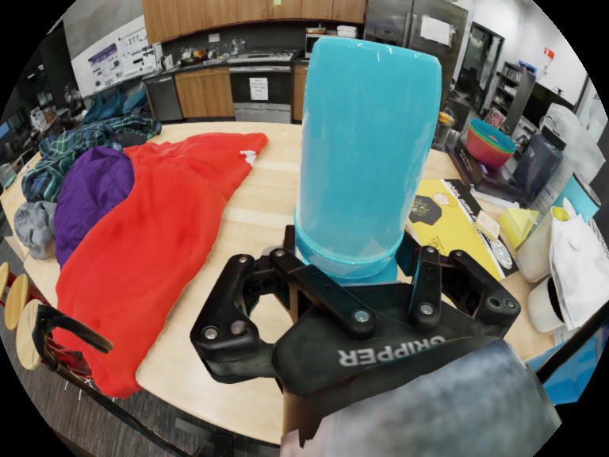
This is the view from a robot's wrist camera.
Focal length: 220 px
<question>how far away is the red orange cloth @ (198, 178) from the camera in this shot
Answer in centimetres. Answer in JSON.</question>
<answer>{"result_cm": 31.8}</answer>
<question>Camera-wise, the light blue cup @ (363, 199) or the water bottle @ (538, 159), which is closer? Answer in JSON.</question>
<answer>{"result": "light blue cup"}</answer>
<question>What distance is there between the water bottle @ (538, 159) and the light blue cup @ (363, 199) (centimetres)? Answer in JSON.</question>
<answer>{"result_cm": 52.7}</answer>
